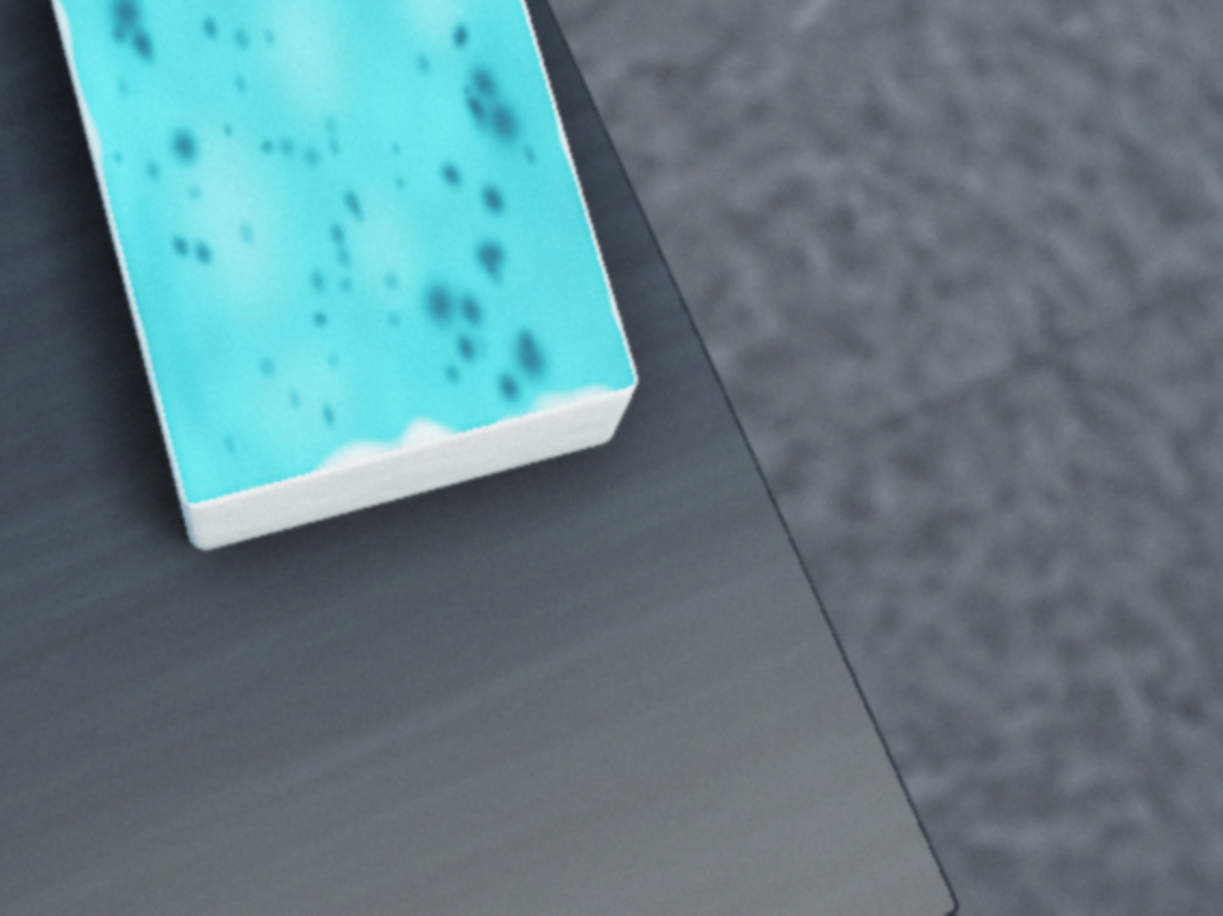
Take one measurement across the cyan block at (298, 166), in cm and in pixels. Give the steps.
True size ≈ 4.9 cm
Opposite edges: (107, 216), (554, 100)
Size in the image = √((554 − 107)² + (216 − 100)²) = 462 px
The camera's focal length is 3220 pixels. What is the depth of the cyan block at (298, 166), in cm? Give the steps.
Depth = focal length × true size / size in the image = 3220 × 4.9 / 462 = 34.2 cm
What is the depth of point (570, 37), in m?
0.851
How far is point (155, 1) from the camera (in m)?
0.345
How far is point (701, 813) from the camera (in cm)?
35.2
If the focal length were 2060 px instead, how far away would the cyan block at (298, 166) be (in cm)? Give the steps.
Depth = focal length × true size / size in the image = 2060 × 4.9 / 462 = 21.8 cm
